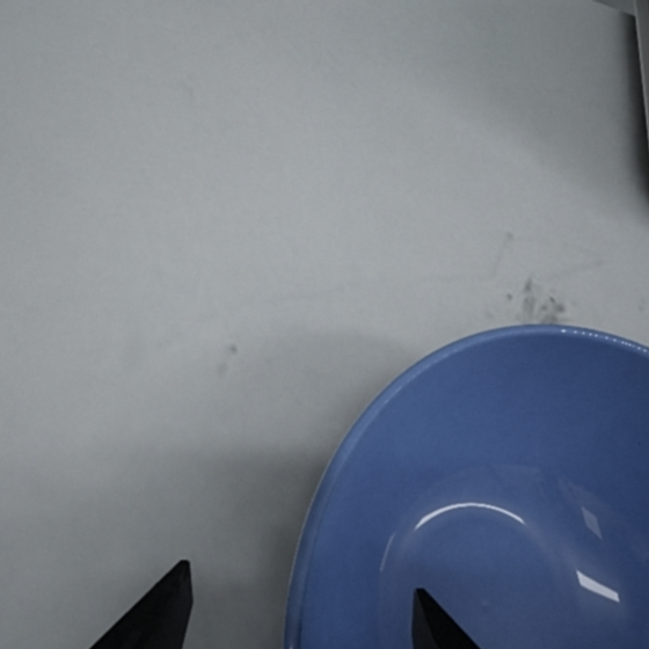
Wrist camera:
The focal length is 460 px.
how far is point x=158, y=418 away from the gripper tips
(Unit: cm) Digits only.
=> 7.9
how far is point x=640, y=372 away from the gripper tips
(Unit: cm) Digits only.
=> 9.9
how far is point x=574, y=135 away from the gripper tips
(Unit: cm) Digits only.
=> 25.7
